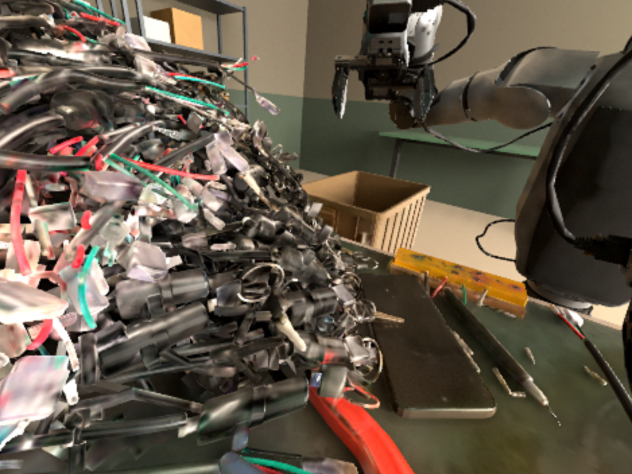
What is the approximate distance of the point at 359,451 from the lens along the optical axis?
0.541 feet

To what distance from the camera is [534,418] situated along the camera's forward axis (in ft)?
0.673

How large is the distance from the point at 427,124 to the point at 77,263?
0.523m

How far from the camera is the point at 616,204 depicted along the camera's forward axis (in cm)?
31.7

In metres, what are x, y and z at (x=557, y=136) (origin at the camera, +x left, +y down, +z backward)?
(-0.292, -0.121, -0.340)

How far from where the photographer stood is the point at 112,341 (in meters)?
0.141

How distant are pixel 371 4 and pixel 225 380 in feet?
1.161

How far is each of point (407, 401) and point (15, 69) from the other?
1.101 feet

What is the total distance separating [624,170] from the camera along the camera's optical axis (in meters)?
0.299

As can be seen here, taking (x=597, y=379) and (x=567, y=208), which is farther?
(x=567, y=208)

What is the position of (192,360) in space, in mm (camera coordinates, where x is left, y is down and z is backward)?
(77, 77, -174)

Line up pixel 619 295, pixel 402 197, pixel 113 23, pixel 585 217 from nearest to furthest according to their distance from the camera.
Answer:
pixel 113 23 < pixel 585 217 < pixel 619 295 < pixel 402 197

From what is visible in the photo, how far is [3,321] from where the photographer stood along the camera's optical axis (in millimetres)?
108

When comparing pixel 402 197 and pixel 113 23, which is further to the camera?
pixel 402 197

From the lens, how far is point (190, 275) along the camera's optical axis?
0.177m

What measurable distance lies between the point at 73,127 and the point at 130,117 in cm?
6.9

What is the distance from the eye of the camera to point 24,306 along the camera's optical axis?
4.36 inches
